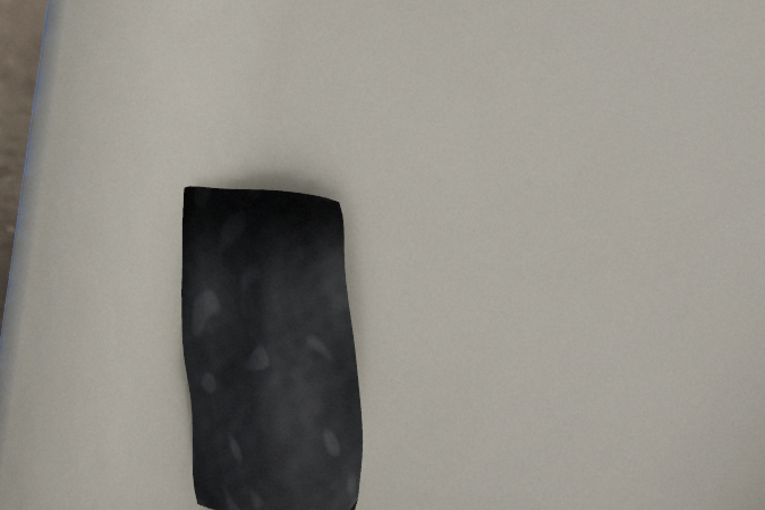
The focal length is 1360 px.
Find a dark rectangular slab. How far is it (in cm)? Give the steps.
Location: (256, 353)
Endpoints: (183, 359), (354, 345)
Apparent size = √((354 - 183)² + (359 - 345)²) = 172 px
True size ≈ 3.3 cm
Distance = focal length × true size / apparent size = 1360 × 3.3 / 172 = 26.1 cm
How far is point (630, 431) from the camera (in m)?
0.261
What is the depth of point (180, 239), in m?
0.267
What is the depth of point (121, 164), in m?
0.268
